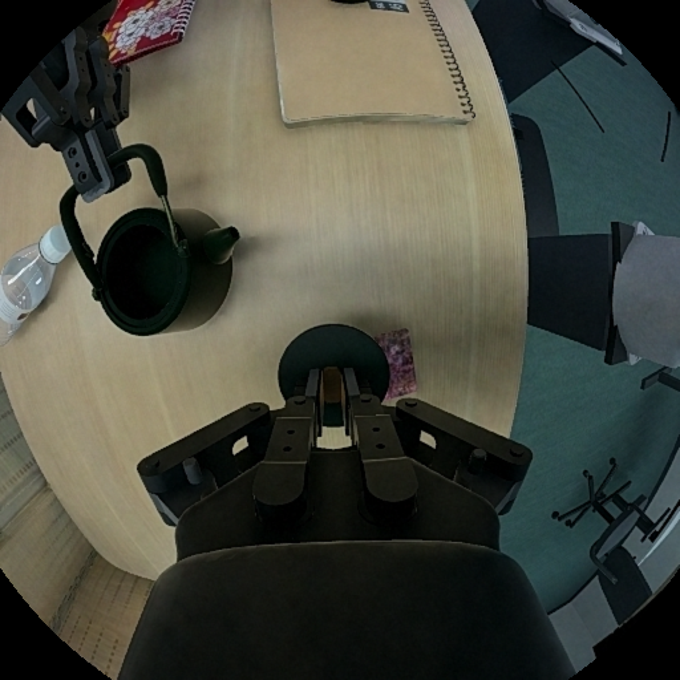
Is my hand nearer to the black container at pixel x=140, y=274 or to the clear plastic bottle at pixel x=32, y=272? The black container.
For alignment with the brown spiral notebook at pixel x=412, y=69, is a rightward move of the end effector required? Answer yes or no. Yes.
how far up or down should you move the gripper, in its own frame, to line up on the brown spiral notebook? 23.8 centimetres up.
